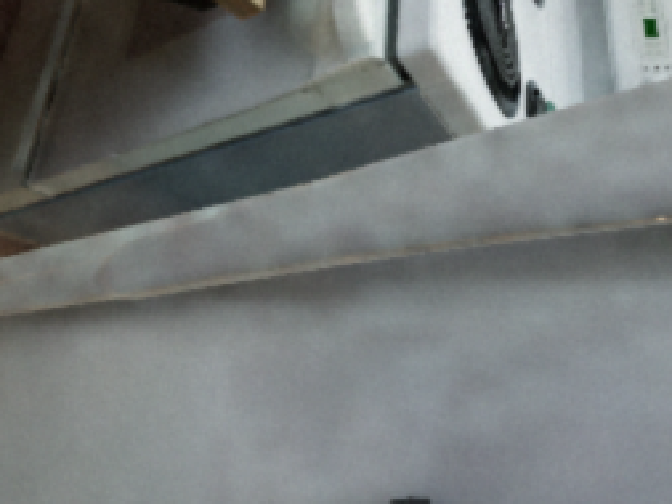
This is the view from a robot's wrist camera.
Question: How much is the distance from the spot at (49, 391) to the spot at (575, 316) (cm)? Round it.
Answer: My estimate is 25 cm.

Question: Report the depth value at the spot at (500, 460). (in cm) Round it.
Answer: It's roughly 14 cm from the lens.

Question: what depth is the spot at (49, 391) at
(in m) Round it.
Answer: 0.27 m or so.

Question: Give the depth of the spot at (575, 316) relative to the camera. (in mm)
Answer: It's 135 mm away.

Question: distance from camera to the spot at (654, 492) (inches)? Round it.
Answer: It's 4 in away.

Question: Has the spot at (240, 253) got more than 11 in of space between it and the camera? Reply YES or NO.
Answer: NO

